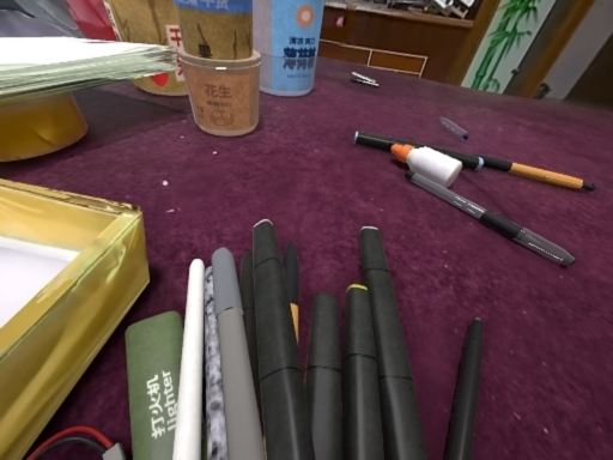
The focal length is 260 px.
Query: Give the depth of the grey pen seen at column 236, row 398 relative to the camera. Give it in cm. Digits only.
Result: 9.5
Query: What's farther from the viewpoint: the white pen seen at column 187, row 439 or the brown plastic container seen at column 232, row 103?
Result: brown plastic container
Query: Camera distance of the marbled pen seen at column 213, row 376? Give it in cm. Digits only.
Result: 10.6
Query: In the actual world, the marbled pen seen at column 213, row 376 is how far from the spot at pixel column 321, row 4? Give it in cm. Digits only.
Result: 43.1
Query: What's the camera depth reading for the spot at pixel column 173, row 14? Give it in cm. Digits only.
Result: 29.5
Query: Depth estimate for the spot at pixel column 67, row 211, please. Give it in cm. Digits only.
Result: 12.4
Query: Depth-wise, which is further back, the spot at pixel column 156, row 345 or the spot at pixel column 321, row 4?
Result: spot at pixel column 321, row 4
